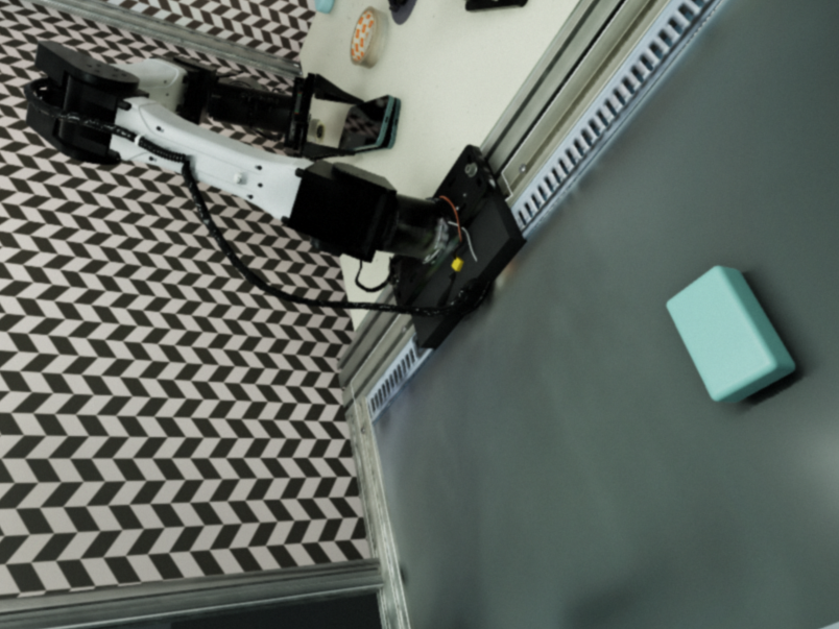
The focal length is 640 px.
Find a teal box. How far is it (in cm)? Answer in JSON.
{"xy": [737, 322], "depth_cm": 36.7}
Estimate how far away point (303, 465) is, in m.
0.784
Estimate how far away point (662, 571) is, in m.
0.418
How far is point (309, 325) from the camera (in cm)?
93.9
